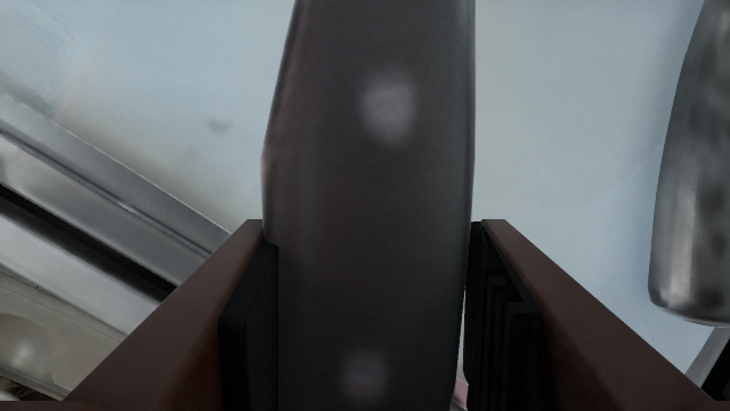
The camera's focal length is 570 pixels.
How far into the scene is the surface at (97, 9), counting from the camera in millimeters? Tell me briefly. Maybe 163 mm.
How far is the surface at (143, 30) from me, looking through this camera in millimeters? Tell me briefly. Around 165 mm.
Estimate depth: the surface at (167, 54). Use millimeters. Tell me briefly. It's 166 mm away.
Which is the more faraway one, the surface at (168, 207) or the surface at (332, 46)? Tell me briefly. The surface at (168, 207) is the more distant one.
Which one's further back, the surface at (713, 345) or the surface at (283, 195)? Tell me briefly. I'd go with the surface at (713, 345).
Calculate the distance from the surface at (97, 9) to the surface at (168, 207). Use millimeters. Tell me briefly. Roughly 64 mm in a straight line.
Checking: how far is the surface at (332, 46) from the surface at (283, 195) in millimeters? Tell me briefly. My estimate is 24 mm.
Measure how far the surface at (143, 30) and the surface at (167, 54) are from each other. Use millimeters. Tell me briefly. It's about 9 mm.
